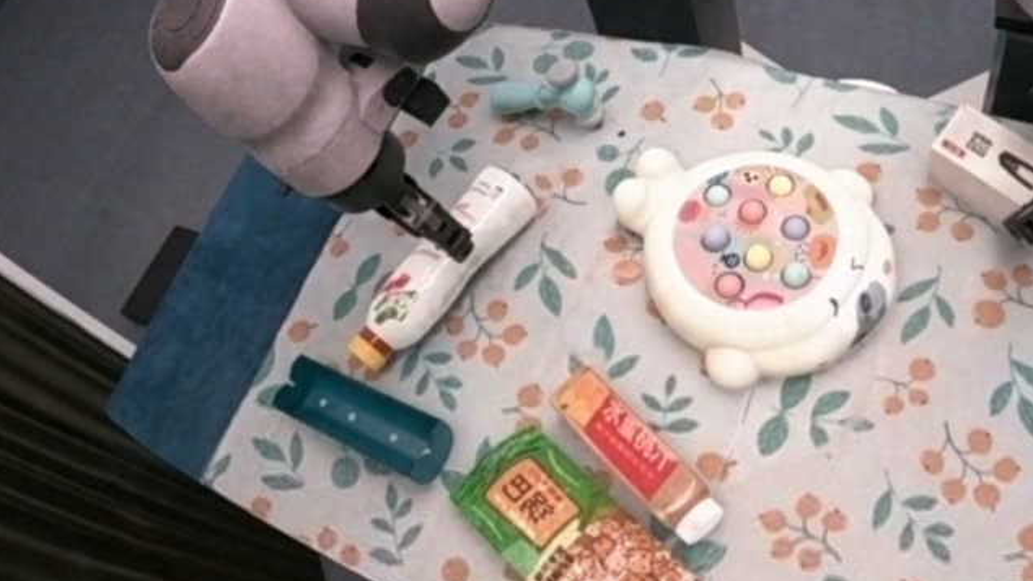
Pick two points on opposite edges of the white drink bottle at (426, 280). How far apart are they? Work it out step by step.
Real size ~ 20.3 cm
Endpoints: (369, 344), (519, 181)
Size in the image = sqrt((519 - 369)**2 + (344 - 181)**2) = 222 px
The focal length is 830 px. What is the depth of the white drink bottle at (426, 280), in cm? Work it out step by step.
Depth = focal length * real size / size in the image = 830 * 20.3 / 222 = 75.9 cm
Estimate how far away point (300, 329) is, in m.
0.809
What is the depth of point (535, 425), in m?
0.694
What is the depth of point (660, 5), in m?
0.950
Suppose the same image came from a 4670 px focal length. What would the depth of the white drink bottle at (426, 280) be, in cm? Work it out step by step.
Depth = focal length * real size / size in the image = 4670 * 20.3 / 222 = 427.0 cm
